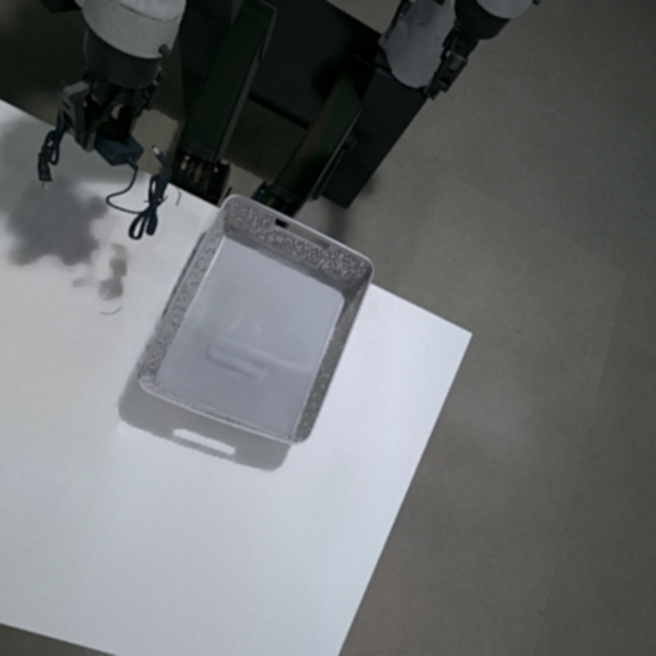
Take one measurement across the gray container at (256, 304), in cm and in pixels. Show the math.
Real size ~ 29.6 cm
Opposite edges: (178, 286), (341, 359)
Size in the image = sqrt((341 - 178)**2 + (359 - 286)**2) = 179 px
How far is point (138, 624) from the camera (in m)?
0.787
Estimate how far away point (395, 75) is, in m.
1.140
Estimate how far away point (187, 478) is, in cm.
84.1
